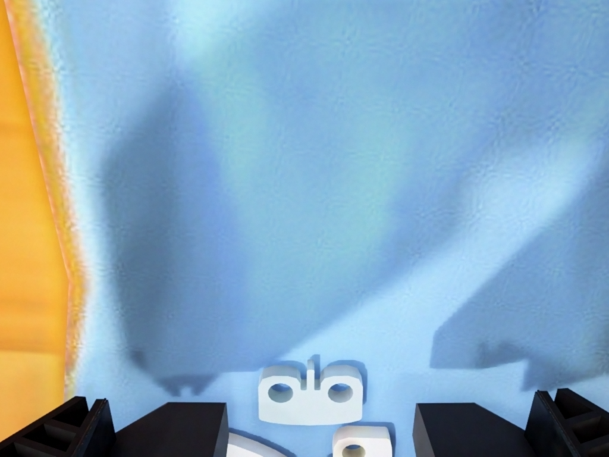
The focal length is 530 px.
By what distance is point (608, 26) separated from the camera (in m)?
0.068

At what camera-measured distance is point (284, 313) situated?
0.087 metres

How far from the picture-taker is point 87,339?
0.287ft

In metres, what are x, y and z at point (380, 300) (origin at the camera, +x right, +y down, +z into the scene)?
(0.012, 0.012, 0.086)

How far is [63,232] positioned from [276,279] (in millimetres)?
32

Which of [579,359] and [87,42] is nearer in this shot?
[87,42]

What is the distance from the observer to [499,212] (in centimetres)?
8.0

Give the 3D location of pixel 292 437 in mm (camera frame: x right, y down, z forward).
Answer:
(-2, 39, 99)

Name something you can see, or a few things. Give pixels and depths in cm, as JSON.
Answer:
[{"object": "small white plastic plate", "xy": [307, 393], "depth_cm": 9.1}]

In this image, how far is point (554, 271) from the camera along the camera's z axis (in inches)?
3.31

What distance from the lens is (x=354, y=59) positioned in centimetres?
7.0

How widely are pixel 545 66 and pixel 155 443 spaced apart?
7.2 cm

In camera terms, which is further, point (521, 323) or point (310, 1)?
point (521, 323)

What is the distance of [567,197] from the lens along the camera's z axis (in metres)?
0.079

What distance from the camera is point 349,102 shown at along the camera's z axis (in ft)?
0.237
